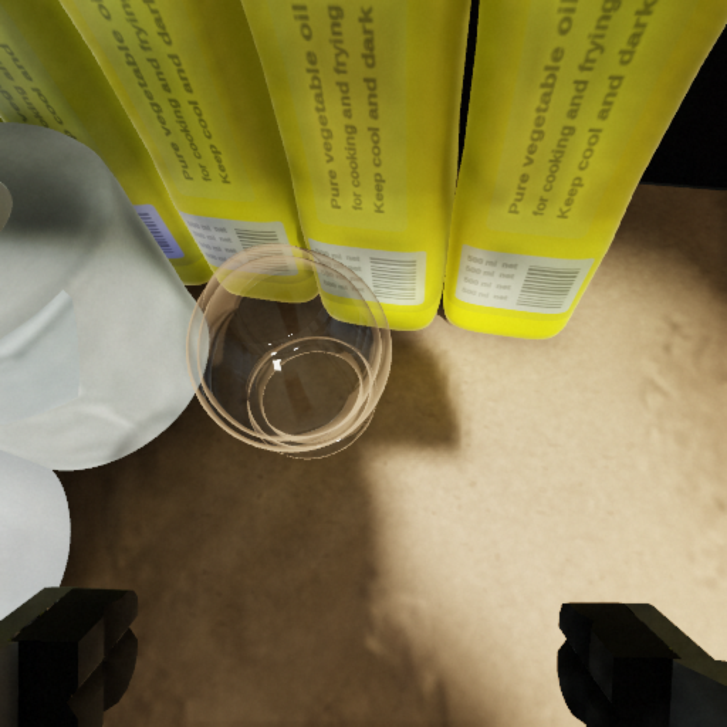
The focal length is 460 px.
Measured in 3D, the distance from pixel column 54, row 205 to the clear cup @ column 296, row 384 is 100 mm.
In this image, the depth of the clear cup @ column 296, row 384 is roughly 138 mm.
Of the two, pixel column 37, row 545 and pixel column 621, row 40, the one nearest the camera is pixel column 621, row 40.
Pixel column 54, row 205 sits 149 mm from the camera.
